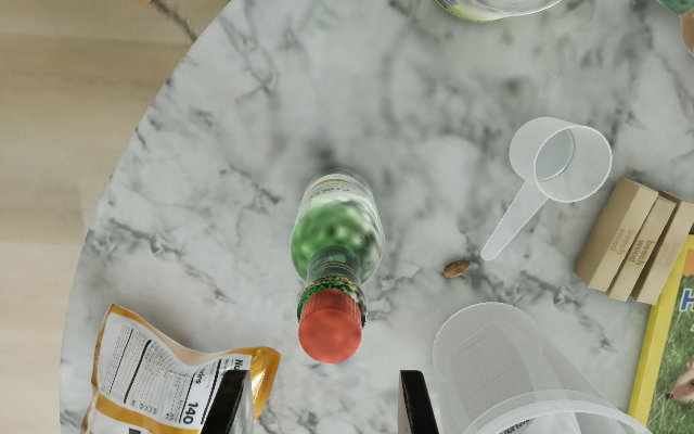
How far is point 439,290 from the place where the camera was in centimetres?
37.0

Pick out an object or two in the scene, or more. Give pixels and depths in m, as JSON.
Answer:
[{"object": "almond", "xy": [457, 265], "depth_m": 0.356}, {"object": "green bottle", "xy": [324, 222], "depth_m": 0.243}, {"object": "plastic container", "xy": [477, 368], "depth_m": 0.298}, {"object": "wooden block", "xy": [608, 255], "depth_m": 0.334}, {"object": "white measuring scoop", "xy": [562, 168], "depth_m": 0.340}]

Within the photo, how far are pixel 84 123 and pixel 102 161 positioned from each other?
0.287 feet

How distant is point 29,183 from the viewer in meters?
1.110

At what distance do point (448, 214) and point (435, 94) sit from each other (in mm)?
84

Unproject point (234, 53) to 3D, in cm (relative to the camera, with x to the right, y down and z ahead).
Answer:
(-7.2, -10.5, 31.8)

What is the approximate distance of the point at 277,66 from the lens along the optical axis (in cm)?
32.1

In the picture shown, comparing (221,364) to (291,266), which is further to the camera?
(291,266)

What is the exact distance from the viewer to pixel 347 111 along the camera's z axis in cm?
32.9

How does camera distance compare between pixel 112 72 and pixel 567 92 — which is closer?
pixel 567 92

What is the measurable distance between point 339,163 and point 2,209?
43.66 inches

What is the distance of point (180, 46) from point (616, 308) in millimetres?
946

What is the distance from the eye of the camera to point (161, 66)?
1033 millimetres

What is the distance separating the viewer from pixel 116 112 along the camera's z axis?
1061mm

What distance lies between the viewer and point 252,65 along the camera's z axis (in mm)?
320

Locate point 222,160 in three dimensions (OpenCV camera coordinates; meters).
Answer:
(-0.085, -0.039, 0.339)

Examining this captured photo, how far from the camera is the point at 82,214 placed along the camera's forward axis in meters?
1.132

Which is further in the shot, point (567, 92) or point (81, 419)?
point (81, 419)
